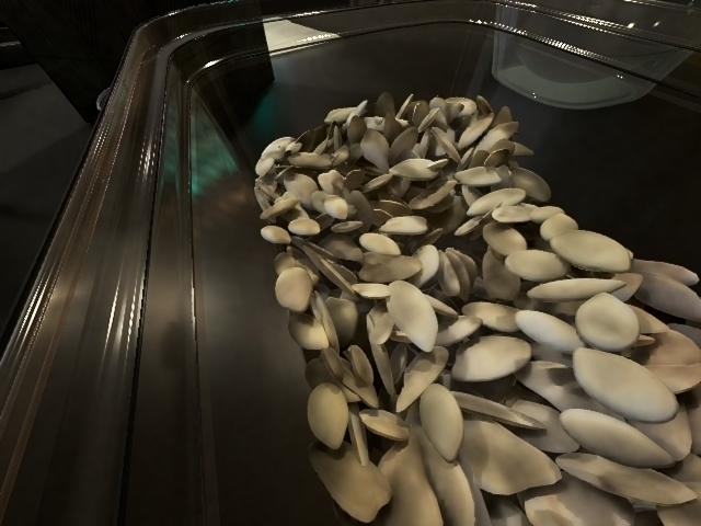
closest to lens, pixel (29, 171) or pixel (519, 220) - pixel (519, 220)
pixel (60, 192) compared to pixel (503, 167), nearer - pixel (503, 167)
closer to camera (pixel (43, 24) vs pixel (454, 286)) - pixel (454, 286)
